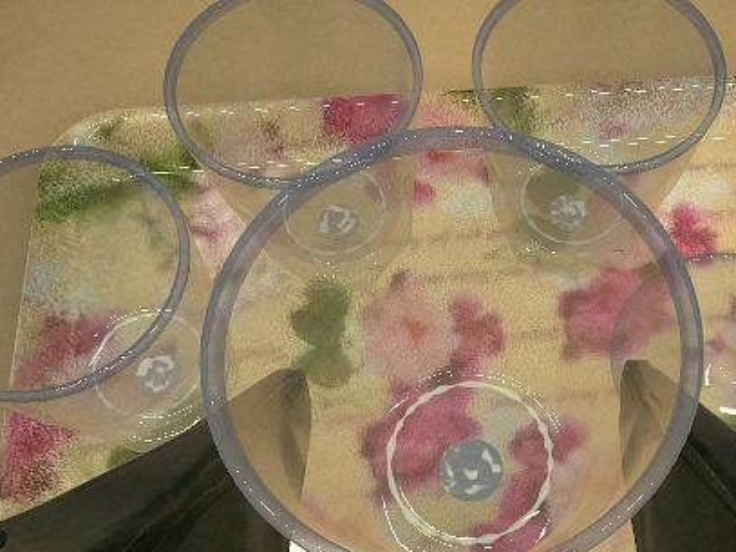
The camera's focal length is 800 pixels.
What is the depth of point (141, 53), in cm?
29.6
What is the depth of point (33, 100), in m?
0.288
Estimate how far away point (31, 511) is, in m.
0.083
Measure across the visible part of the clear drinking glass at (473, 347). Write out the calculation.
True span ≈ 6.3 cm
Endpoints: (228, 470), (676, 246)
Span in pixels = √((676 − 228)² + (470 − 246)²) = 501 px
